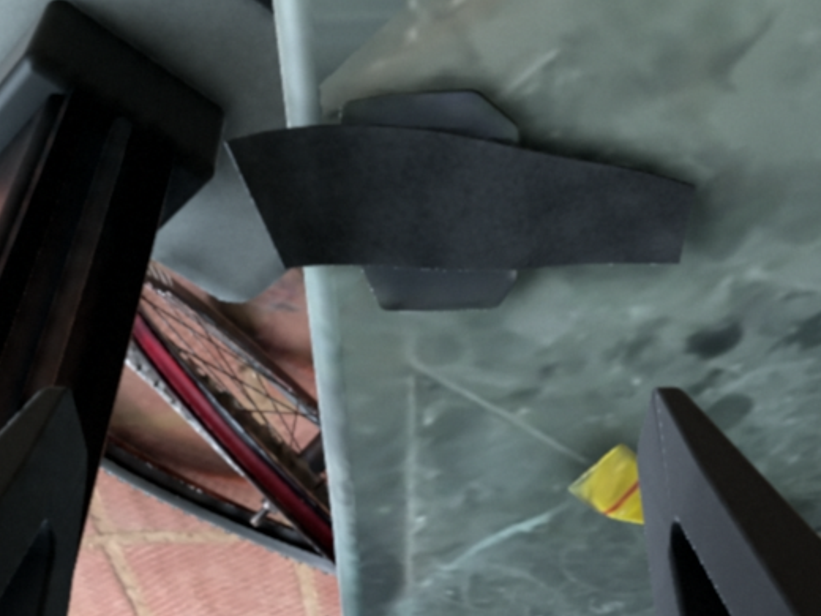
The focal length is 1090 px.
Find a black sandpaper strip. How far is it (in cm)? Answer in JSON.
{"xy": [635, 215], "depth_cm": 25.4}
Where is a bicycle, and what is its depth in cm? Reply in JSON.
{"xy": [149, 346], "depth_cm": 85.9}
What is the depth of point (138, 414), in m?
1.410
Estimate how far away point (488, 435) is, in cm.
31.6
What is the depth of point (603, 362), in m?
0.296
